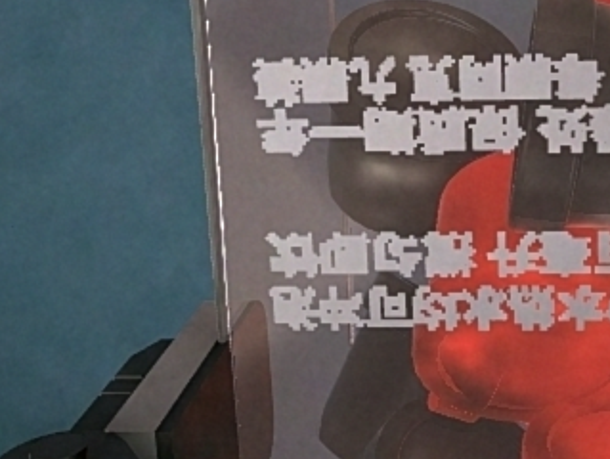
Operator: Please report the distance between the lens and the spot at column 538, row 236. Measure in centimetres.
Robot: Looks like 13cm.
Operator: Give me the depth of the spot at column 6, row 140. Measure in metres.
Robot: Roughly 0.34m.
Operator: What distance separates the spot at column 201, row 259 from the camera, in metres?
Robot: Roughly 0.34m.
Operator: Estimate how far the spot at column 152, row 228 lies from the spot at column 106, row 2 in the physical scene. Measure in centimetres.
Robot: Around 6cm.
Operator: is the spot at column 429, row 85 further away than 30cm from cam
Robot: No
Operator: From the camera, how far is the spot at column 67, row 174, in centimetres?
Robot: About 34cm from the camera.
